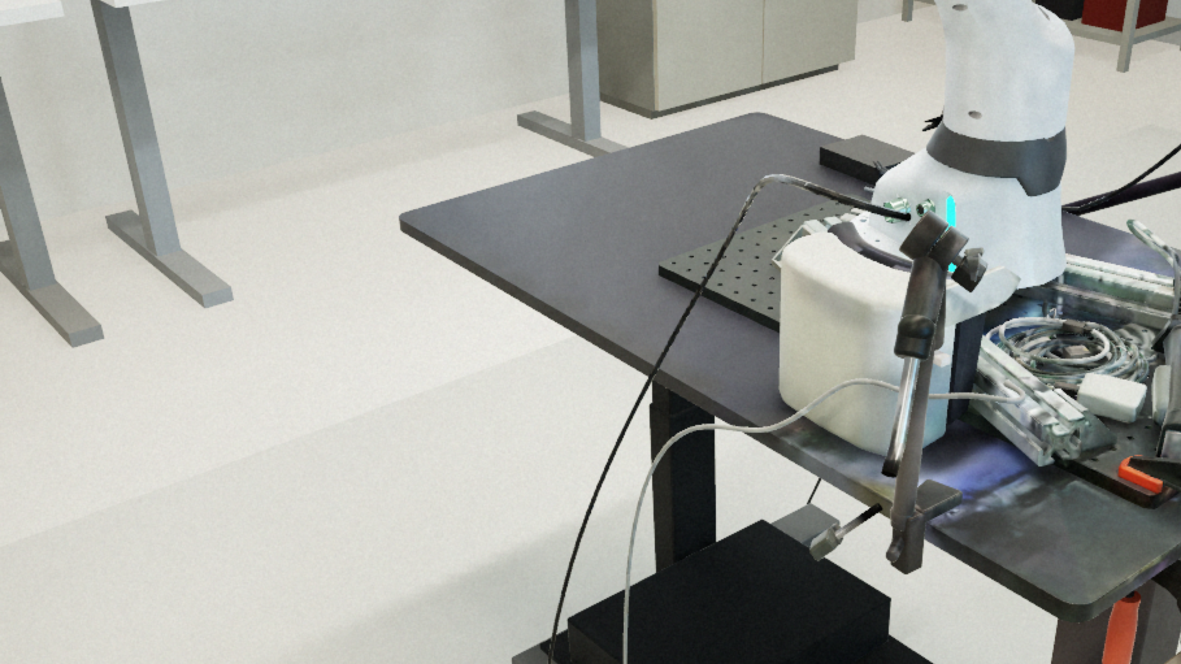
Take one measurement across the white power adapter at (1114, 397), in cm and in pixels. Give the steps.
Real size ≈ 5.4 cm
Endpoints: (1078, 390), (1143, 404)
Size in the image = √((1143 − 1078)² + (404 − 390)²) = 66 px
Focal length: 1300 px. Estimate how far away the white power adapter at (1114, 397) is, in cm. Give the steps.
Depth = focal length × real size ÷ size in the image = 1300 × 5.4 ÷ 66 = 106.4 cm
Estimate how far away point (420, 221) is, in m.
1.573
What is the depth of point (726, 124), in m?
1.862
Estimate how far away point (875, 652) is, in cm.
177.7
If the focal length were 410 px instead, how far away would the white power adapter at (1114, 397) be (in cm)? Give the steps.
Depth = focal length × real size ÷ size in the image = 410 × 5.4 ÷ 66 = 33.5 cm
